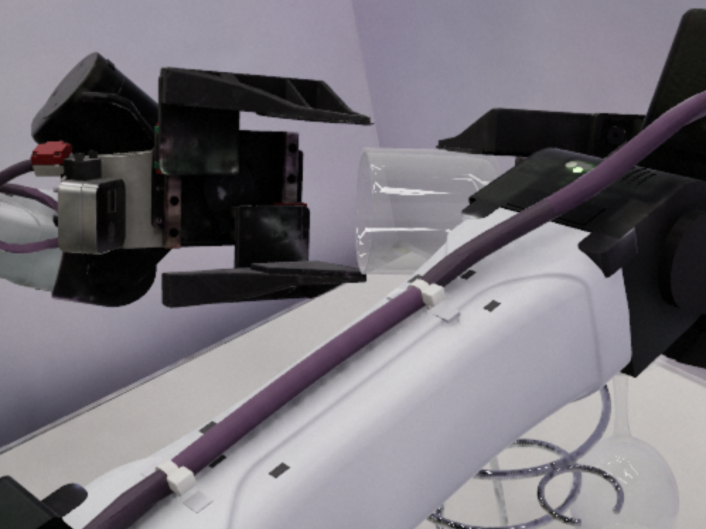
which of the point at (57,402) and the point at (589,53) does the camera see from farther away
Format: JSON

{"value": "point at (57,402)"}

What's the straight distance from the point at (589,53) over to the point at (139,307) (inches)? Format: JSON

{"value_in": 23}

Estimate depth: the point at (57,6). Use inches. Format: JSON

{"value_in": 44}

